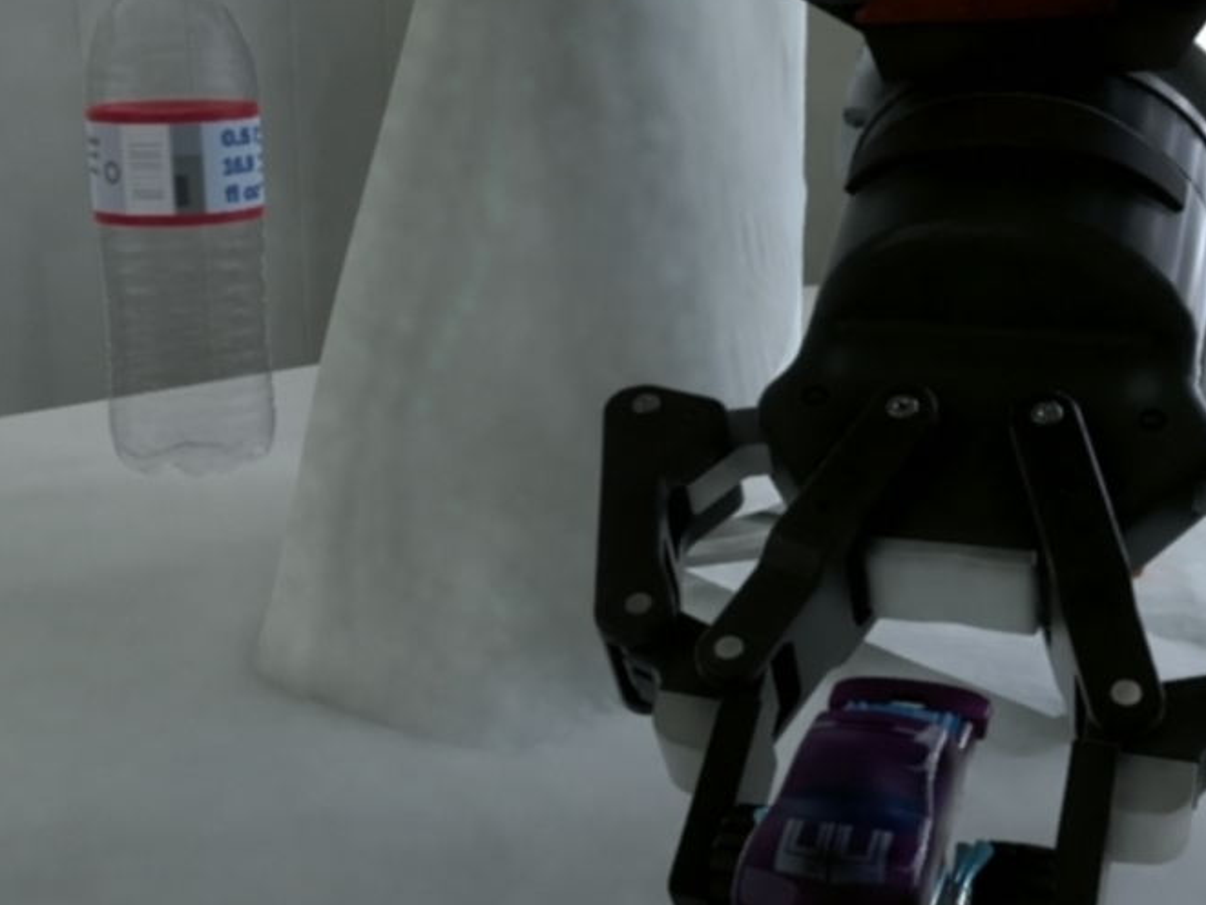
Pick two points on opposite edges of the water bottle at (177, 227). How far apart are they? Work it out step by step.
Actual size ≈ 6.2 cm
Endpoints: (95, 231), (264, 223)
Size in pixels = sqrt((264 - 95)^2 + (231 - 223)^2) = 169 px
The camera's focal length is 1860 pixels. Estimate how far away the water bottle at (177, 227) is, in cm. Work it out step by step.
Distance = focal length * actual size / size in pixels = 1860 * 6.2 / 169 = 68.2 cm
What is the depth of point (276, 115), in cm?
138.9
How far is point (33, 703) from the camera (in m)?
0.49
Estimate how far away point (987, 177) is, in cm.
33.5
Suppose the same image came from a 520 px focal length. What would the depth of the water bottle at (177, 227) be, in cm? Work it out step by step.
Distance = focal length * actual size / size in pixels = 520 * 6.2 / 169 = 19.1 cm
